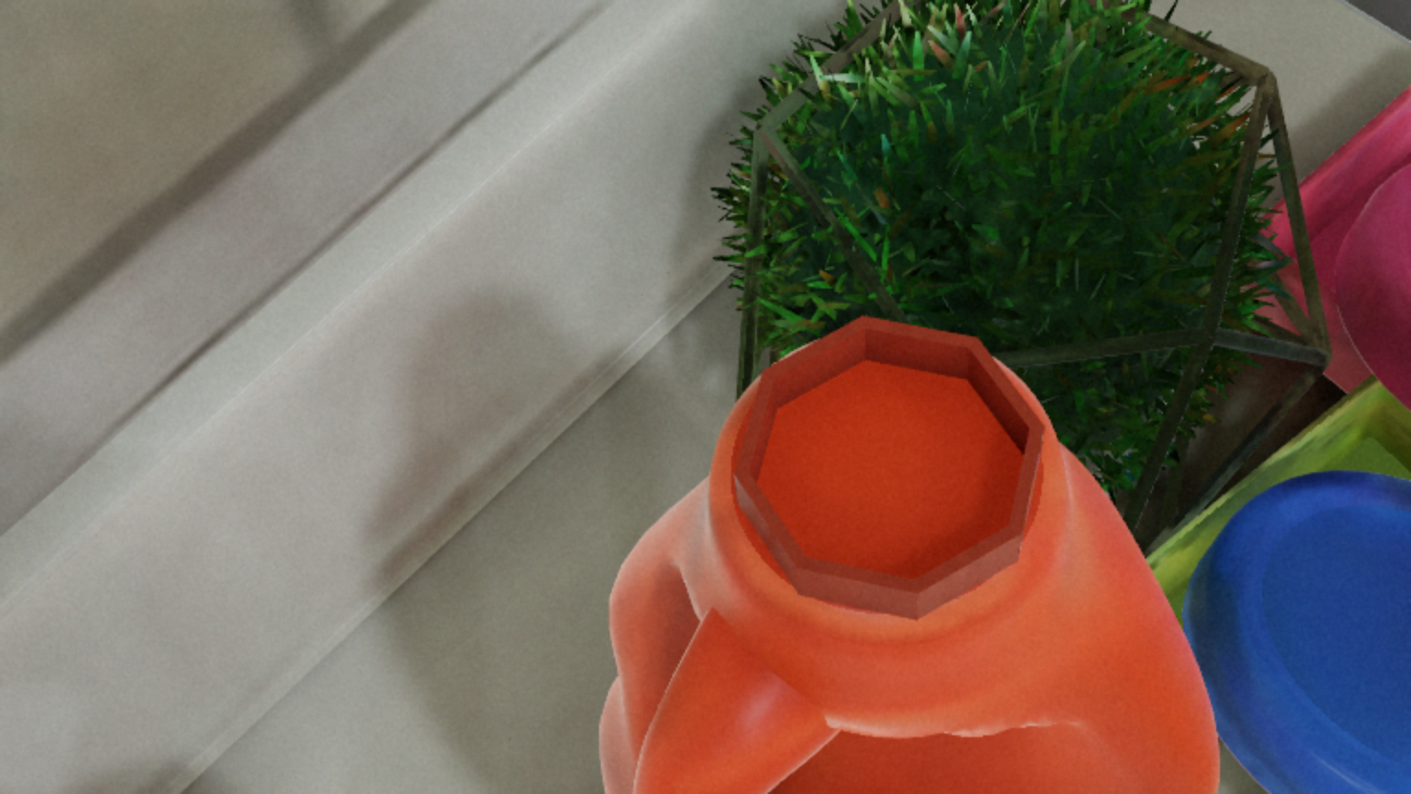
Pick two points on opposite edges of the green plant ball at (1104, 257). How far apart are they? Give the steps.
True span ≈ 12.9 cm
Edge pixels: (757, 125), (1330, 343)
Span in the image = sqrt((1330 - 757)^2 + (343 - 125)^2) = 613 px
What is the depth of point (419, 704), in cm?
46.9
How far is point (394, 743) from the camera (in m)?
0.465
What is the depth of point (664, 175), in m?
0.470
